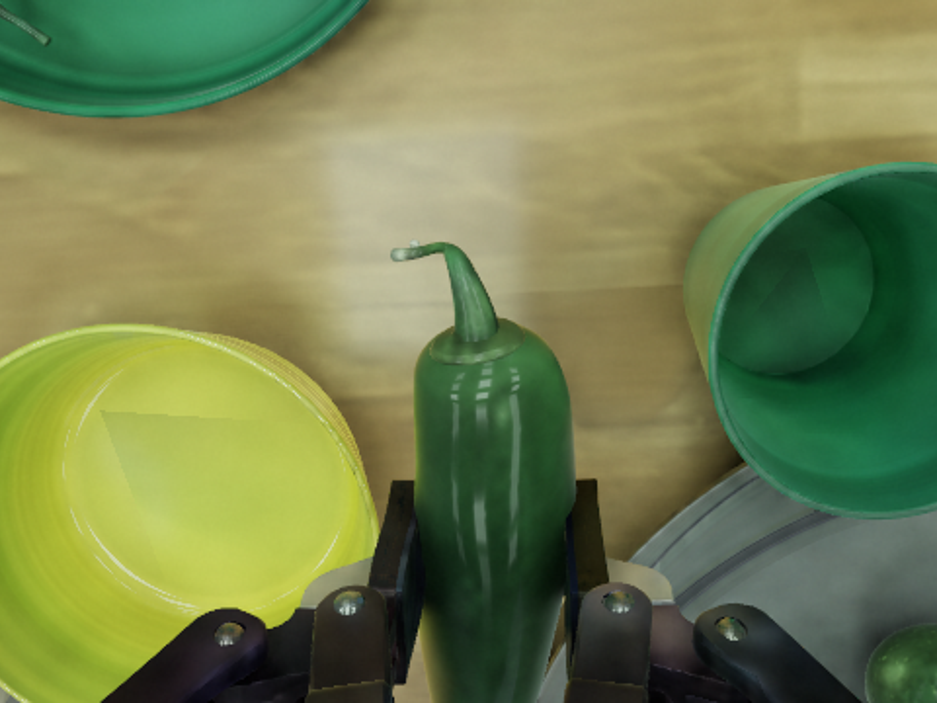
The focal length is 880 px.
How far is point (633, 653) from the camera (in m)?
0.135
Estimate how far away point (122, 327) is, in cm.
21.5
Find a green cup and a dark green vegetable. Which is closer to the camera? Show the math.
Green cup: at (887, 375), depth: about 23.5 cm
Dark green vegetable: at (498, 557), depth: about 16.5 cm
Compare the depths: 16.5 < 23.5
Closer to the camera: dark green vegetable
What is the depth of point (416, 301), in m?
0.263
